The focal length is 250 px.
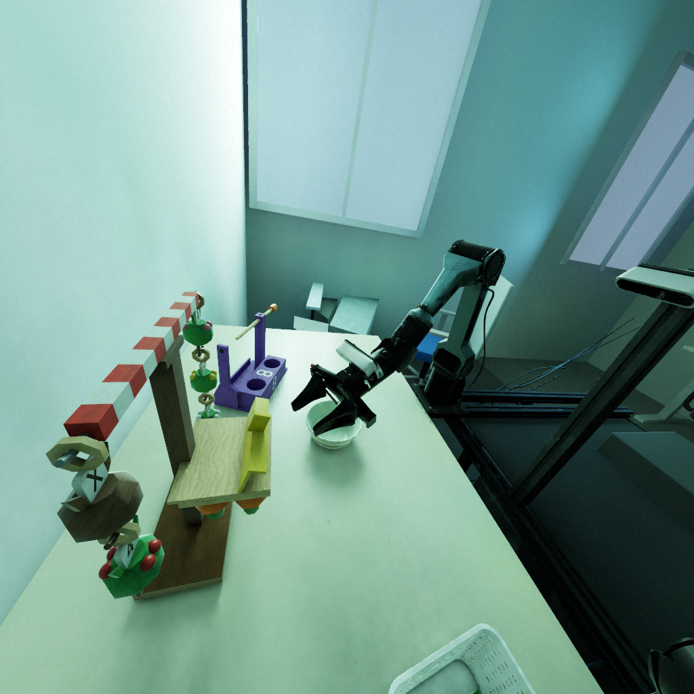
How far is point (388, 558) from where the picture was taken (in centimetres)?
40.3

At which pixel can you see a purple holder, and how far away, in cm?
(251, 377), 64.6 cm

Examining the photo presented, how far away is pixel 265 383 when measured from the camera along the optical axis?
2.093 feet

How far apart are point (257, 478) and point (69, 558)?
0.951ft

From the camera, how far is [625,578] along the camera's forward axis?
44.6 centimetres

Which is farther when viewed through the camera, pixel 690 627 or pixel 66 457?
pixel 690 627

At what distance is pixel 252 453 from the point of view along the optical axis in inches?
11.77

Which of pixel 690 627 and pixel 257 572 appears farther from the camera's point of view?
pixel 690 627

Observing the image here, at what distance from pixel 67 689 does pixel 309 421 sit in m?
0.416

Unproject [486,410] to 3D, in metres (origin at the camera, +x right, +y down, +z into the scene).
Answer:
(0.421, 0.191, 0.762)

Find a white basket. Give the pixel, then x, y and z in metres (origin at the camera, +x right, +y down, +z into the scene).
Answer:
(445, 674), at (0.120, 0.397, 0.307)

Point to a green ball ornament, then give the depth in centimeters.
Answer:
(129,575), 19.5 centimeters

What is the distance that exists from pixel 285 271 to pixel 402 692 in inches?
81.59

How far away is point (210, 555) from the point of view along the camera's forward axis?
0.354m

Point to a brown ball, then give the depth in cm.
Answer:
(112, 506), 15.8 cm

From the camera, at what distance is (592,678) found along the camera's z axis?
0.328 meters

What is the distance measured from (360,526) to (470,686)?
207mm

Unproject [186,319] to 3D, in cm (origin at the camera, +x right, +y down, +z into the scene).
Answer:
(-18.7, -3.2, 29.6)

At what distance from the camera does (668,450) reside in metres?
0.672

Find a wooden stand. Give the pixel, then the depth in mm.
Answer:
(245, 446), 335 mm

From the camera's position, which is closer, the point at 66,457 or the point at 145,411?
the point at 66,457

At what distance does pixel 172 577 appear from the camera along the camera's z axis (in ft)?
1.076

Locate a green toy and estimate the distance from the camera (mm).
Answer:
(200, 381), 398 mm
